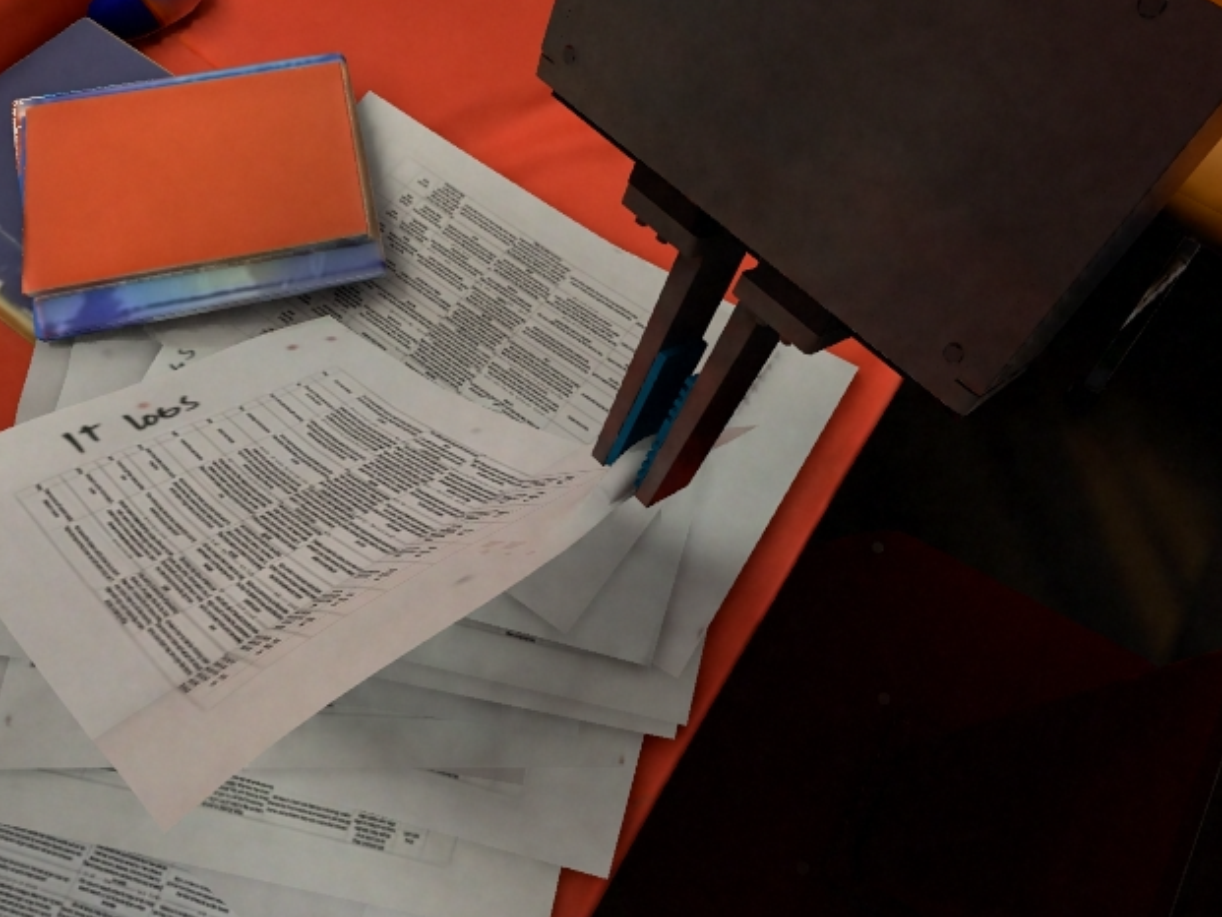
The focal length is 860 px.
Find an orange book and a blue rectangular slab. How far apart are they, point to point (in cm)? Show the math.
Orange book: at (144, 180), depth ≈ 52.1 cm
Blue rectangular slab: at (65, 305), depth ≈ 49.4 cm
Gap in the image plane ≈ 8.6 cm
Depth gap = 52.1 - 49.4 = 2.7 cm
Straight-line distance = sqrt(gap in the image plane^2 + depth gap^2) = sqrt(8.6^2 + 2.7^2) = 9.0 cm
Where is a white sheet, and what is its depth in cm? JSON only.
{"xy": [437, 707], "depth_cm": 45.2}
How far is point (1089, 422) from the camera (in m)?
1.318
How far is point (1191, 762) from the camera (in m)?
0.331
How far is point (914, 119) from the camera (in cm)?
17.3
